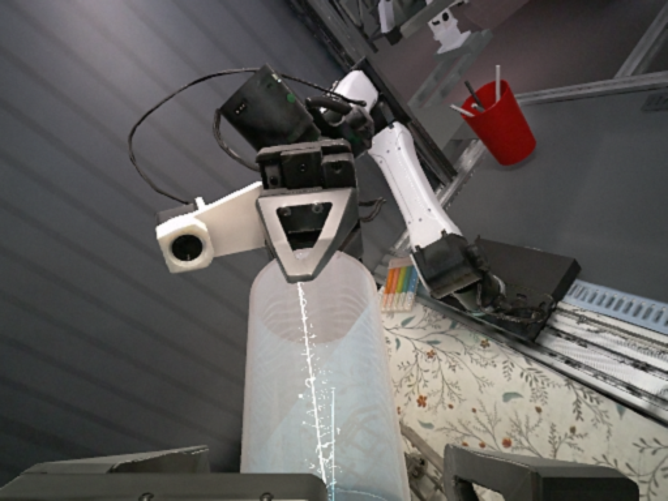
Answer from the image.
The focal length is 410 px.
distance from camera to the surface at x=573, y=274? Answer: 58.1 cm
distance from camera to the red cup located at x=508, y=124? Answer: 76.1 cm
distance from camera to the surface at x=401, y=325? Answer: 75.9 cm
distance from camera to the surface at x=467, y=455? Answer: 13.6 cm
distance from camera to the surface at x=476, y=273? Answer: 54.5 cm
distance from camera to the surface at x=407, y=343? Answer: 72.2 cm
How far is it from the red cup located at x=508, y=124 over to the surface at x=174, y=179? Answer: 60.4 cm
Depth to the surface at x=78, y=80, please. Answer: 59.6 cm
